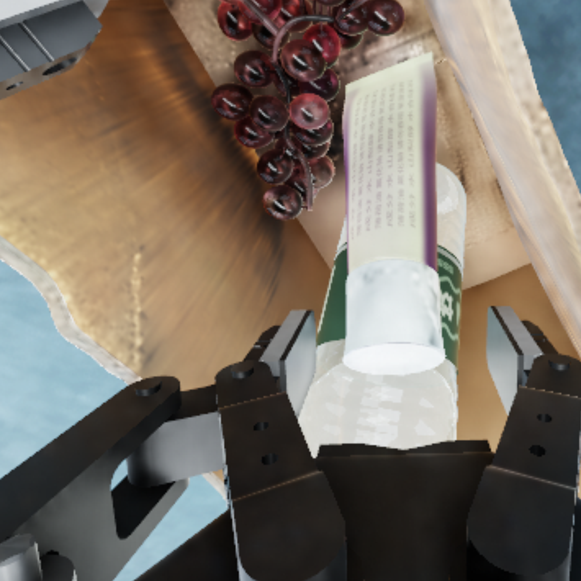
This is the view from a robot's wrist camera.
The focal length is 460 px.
**Give me the range from the camera to the dark red grapes at (272, 15). (in millimeters)**
196 mm.

**Camera-to-point at (470, 269) range in millimeters?**
279 mm.

**Which one is more in the foreground, the point at (557, 437) or the white container at (378, 107)?**
The point at (557, 437).

**In this photo, does the point at (256, 378) lie less than 230 mm from the point the shot was taken from? Answer yes or no.**
Yes.

**How much distance separates the camera from the point at (154, 414) in millimeters?**
108 mm.

**Tell me the distance from the camera to the point at (239, 228). (in millimeters)**
226 mm.

**Could you estimate how far the point at (305, 138) is from the camera in millimeters?**
221 mm.

